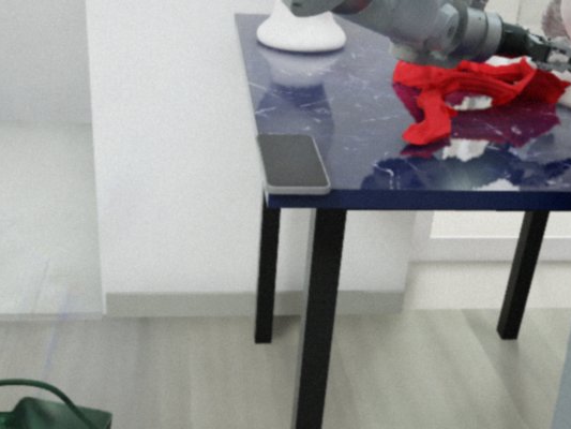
Checking: how far is the green bag near (63, 414) from my camera right now? [meters] No need to be exact.
Answer:
1.3
Depth check: is the phone near (294, 161) in front of the red scarf near (540, 87) from the camera's point of view?
Answer:
Yes.
Could you figure out which of point (103, 235) and point (498, 49) is farther away?
Answer:
point (103, 235)
What distance separates point (411, 13) from the camera? [meters] No need to be exact.
Answer:
0.9
Distance from camera to point (252, 180): does it exceed 1 m?
Answer:
Yes.
Could you estimate how far point (404, 178) is from the camera? [meters] No need to be exact.
Answer:
0.9
Estimate the camera's range to point (541, 301). [meters] No need to be exact.
Answer:
2.1
